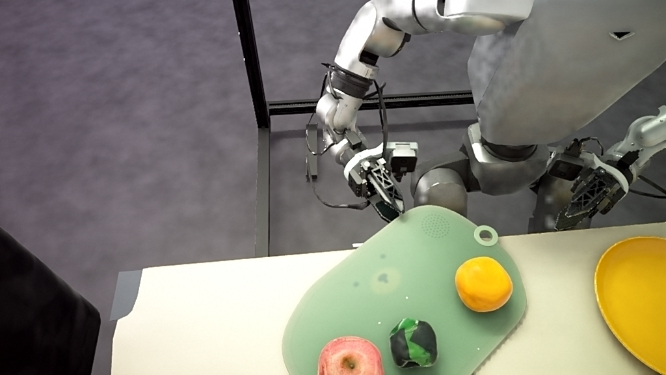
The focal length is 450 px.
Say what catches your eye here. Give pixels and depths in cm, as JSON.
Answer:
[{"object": "orange fruit", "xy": [495, 288], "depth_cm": 52.9}]

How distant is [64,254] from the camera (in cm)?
151.6

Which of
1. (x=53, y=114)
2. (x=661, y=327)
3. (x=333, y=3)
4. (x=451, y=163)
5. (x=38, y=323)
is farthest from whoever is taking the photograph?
(x=333, y=3)

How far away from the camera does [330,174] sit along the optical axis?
5.605 ft

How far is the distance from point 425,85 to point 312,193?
29.72 inches

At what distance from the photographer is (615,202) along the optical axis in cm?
65.1

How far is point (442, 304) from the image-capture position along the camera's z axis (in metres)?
0.57

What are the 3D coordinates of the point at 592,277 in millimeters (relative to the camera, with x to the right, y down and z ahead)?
(348, 120, 606)

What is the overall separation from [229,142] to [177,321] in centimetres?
129.9

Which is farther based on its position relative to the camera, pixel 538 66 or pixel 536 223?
pixel 536 223

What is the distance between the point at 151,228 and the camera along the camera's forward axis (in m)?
1.57

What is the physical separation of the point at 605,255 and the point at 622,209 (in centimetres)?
122.2

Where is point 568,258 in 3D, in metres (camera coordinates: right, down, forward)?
(0.325, 0.097, 0.622)

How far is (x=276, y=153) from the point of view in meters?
1.77

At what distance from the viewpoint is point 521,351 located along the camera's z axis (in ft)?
1.80

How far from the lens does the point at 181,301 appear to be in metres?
0.59

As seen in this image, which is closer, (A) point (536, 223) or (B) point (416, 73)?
(A) point (536, 223)

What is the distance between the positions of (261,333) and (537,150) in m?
0.55
